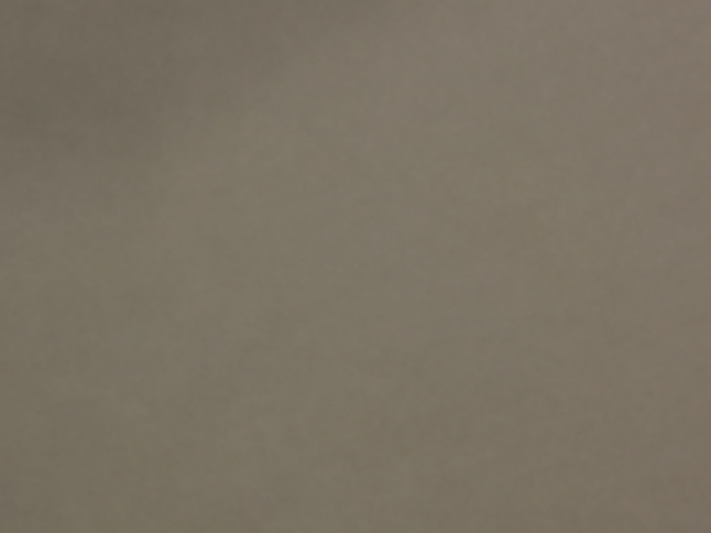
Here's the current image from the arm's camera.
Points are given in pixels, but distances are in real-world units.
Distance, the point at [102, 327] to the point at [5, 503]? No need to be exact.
~2 inches

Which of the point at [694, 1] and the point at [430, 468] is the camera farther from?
The point at [430, 468], by depth.

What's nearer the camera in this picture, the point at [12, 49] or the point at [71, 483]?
I'd say the point at [12, 49].

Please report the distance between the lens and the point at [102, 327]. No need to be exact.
I'd estimate 10 inches.

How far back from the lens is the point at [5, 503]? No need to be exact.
12 inches, roughly.

